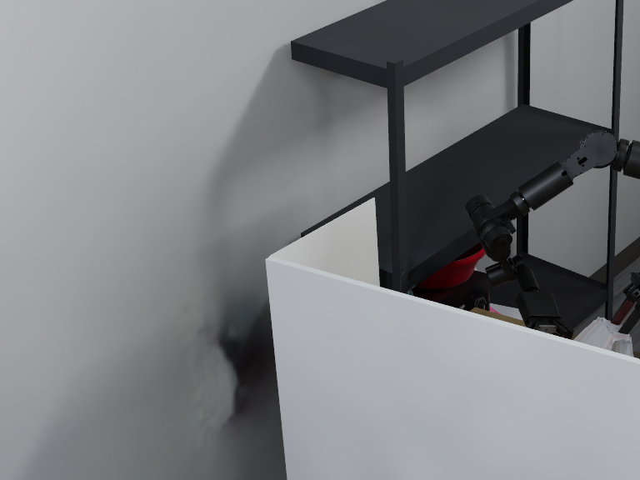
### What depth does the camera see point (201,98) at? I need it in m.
About 3.64 m.

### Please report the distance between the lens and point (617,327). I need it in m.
About 3.47 m.

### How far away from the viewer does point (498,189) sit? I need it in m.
About 4.21 m.

